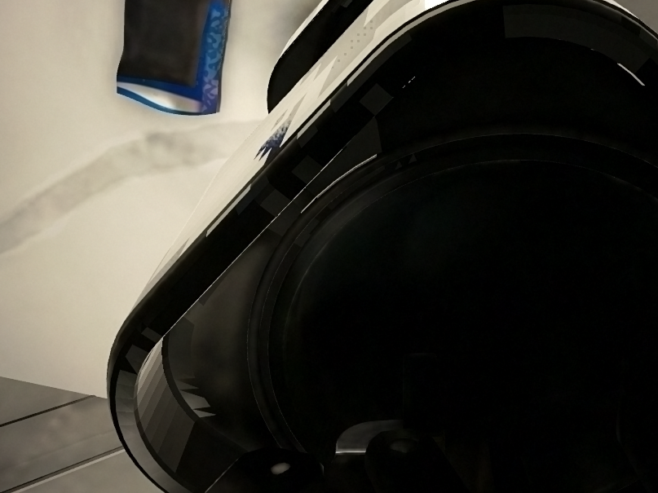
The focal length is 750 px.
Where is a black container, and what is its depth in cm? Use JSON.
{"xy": [602, 271], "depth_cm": 21.8}
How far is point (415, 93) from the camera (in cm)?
14.5
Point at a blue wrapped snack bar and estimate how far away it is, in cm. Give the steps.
Position in the image: (160, 78)
Edges: (124, 34), (223, 45)
Size in the image = √((223 - 124)² + (45 - 34)²) = 100 px
True size ≈ 4.6 cm
Distance = focal length · true size / size in the image = 750 · 4.6 / 100 = 34.5 cm
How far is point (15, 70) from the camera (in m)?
0.375
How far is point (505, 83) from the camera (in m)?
0.144
